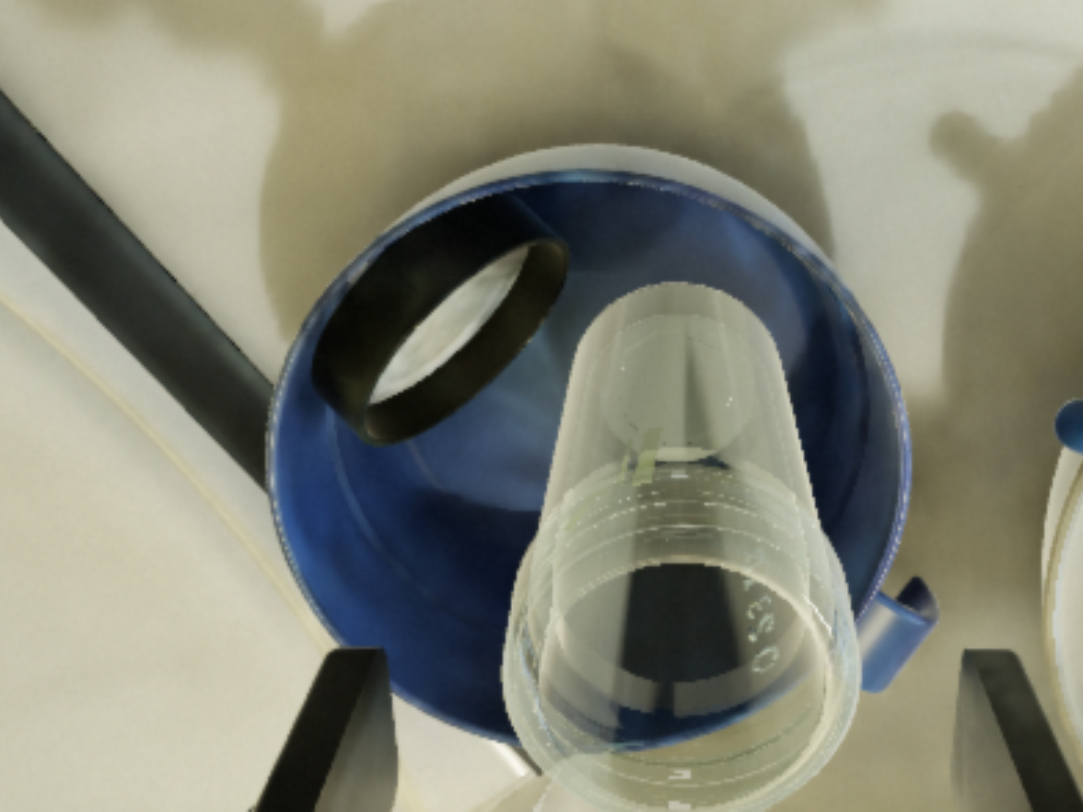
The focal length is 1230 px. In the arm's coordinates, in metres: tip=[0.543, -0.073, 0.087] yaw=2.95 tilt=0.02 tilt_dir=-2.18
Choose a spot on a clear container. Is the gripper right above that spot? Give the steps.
Clear container: pixel (681, 614)
Going straight down, the gripper lands at: (672, 404)
Error right in the picture ≈ 0.001 m
Error up in the picture ≈ -0.016 m
Picture right, in the arm's axes = (cos(yaw), sin(yaw)) = (cos(2.95), sin(2.95)) = (-0.982, 0.190)
Picture up, in the arm's axes = (-sin(yaw), cos(yaw)) = (-0.190, -0.982)
Move = error right · picture right + error up · picture up = 0.001 · (-0.982, 0.190) + (-0.016) · (-0.190, -0.982) = (0.002, 0.016) m
Goal = tip + move = (0.543, -0.073) + (0.002, 0.016) = (0.545, -0.057) m
Length of the move = √(0.002² + 0.016²) = 0.016 m
Lined up (within 0.02 m)? 0.016 < 0.02, so yes
